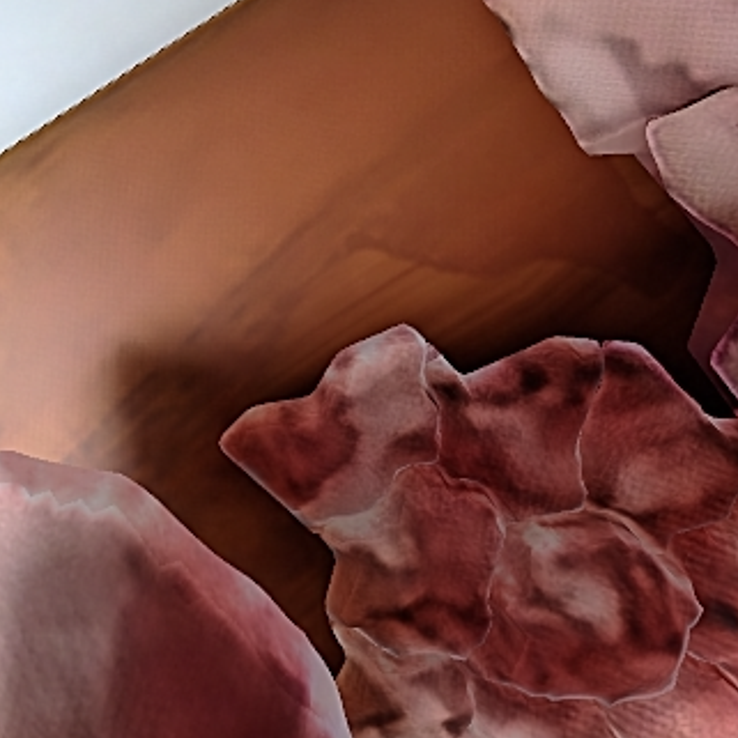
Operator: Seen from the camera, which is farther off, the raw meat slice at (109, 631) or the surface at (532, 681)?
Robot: The surface at (532, 681)
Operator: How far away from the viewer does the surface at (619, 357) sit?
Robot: 18.6 cm
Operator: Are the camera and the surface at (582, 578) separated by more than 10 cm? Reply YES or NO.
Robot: YES
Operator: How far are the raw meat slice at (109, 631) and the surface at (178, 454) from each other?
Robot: 6.4 cm
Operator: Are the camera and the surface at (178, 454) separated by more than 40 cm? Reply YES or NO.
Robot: NO
